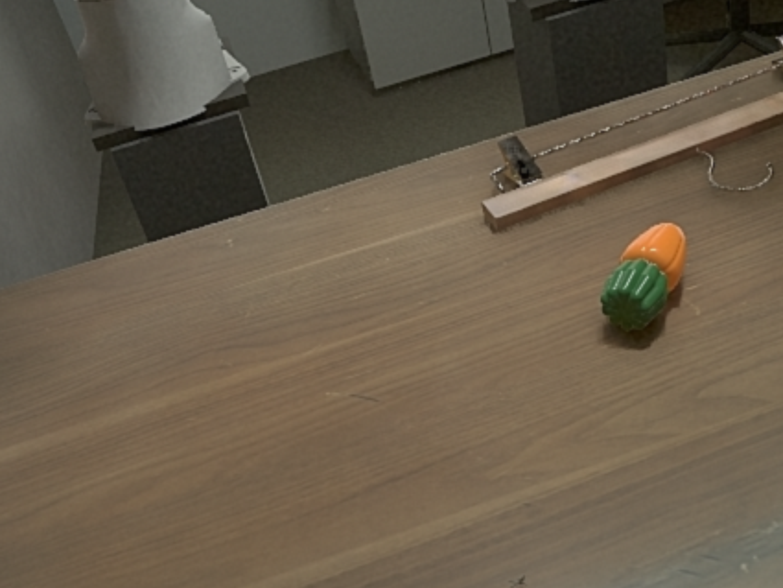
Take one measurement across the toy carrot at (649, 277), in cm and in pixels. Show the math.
True size ~ 3.6 cm
Edges: (621, 259), (670, 291)
Size in the image = sqrt((670 - 621)**2 + (291 - 259)**2) = 59 px
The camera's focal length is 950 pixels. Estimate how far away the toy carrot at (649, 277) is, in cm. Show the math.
Distance from the camera = focal length * true size / size in the image = 950 * 3.6 / 59 = 58.0 cm
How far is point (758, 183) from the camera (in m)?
0.709
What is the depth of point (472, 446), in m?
0.545
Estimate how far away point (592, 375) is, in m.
0.574
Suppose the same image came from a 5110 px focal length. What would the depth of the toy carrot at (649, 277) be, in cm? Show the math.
Distance from the camera = focal length * true size / size in the image = 5110 * 3.6 / 59 = 311.8 cm
